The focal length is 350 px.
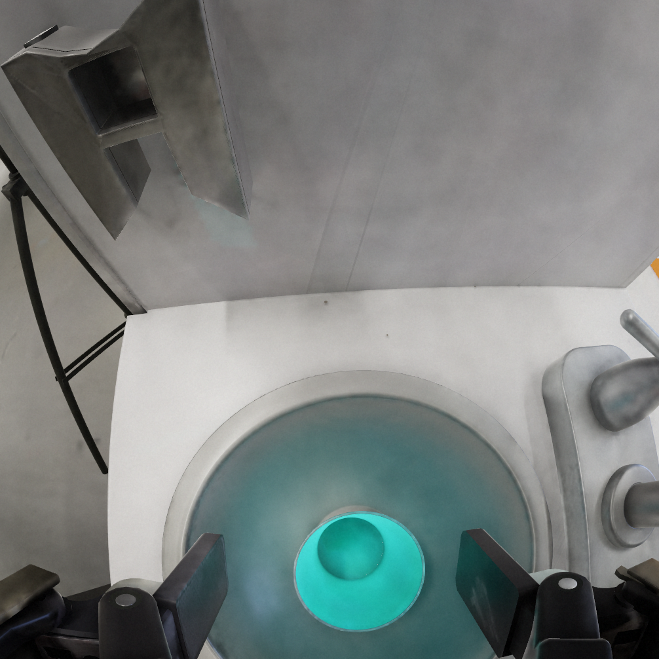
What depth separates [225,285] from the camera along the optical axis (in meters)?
0.15

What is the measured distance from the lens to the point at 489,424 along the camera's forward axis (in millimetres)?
135

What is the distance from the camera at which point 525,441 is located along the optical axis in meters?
0.13

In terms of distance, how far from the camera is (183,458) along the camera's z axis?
0.435 ft

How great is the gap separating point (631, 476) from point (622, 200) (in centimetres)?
11.9

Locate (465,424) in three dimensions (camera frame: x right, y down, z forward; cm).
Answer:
(5.7, 3.9, 13.6)

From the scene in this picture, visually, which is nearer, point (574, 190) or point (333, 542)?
point (574, 190)

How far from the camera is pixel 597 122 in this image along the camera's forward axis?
0.08m

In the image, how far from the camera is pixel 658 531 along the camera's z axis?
94 mm

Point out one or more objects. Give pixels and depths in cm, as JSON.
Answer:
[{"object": "faucet handle", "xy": [611, 401], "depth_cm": 11.1}, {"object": "teal cup", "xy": [334, 566], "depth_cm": 15.9}]

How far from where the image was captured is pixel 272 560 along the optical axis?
0.15m

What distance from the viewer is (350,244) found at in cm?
13.8

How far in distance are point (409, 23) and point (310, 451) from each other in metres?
0.17

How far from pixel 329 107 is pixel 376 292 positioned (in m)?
0.10

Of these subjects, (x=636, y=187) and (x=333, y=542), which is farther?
(x=333, y=542)

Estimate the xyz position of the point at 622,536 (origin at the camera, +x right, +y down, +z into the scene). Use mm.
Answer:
(122, 82, 92)

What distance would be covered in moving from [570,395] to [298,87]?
0.15m

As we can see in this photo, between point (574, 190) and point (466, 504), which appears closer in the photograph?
point (574, 190)
